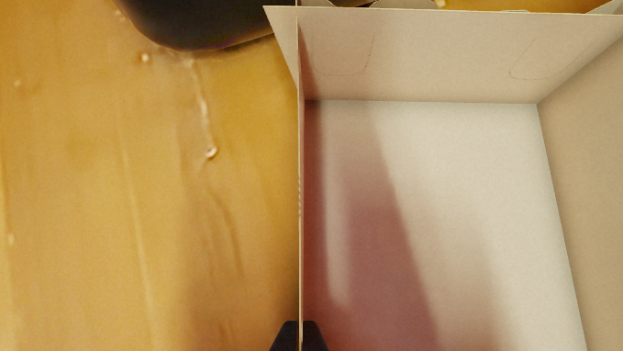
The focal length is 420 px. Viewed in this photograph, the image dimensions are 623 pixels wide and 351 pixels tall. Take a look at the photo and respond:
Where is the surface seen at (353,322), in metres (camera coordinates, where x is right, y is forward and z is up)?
(0.013, 0.136, -0.047)

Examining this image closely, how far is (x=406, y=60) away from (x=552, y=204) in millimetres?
74

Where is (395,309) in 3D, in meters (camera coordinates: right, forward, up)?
(0.027, 0.137, -0.043)

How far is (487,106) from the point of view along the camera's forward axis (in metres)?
0.16

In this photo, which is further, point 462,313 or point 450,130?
point 450,130

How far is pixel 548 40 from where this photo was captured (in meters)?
0.12

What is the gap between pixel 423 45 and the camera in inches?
5.00

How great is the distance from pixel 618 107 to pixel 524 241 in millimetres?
51

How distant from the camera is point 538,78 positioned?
0.14m

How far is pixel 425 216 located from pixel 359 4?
84mm

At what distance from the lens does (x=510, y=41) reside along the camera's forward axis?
0.12 meters

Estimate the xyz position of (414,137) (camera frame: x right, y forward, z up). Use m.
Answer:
(0.038, 0.156, 0.014)

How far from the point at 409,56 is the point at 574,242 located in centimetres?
8.2

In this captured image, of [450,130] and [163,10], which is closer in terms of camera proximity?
[163,10]

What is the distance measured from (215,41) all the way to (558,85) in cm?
12.3

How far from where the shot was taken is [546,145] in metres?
0.15

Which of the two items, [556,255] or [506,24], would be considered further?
[556,255]

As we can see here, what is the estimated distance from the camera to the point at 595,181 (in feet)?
0.43

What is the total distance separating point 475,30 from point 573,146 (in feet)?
0.18

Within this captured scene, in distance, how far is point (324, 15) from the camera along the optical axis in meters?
0.11

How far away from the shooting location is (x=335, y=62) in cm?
13.6
